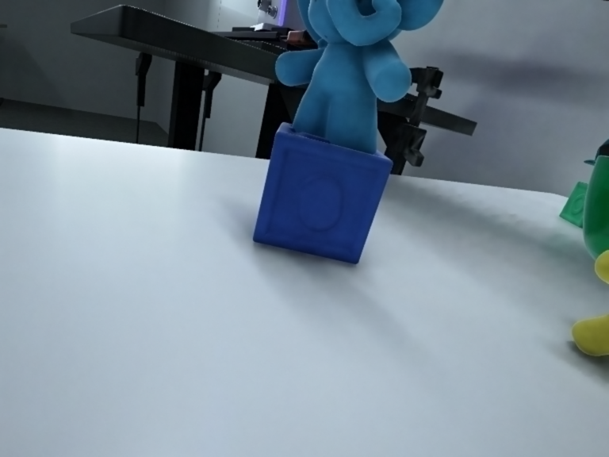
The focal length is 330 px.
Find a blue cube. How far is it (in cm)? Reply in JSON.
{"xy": [330, 195], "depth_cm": 15.3}
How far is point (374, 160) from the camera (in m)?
0.15
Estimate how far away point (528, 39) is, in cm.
88.7
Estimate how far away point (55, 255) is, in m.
0.12
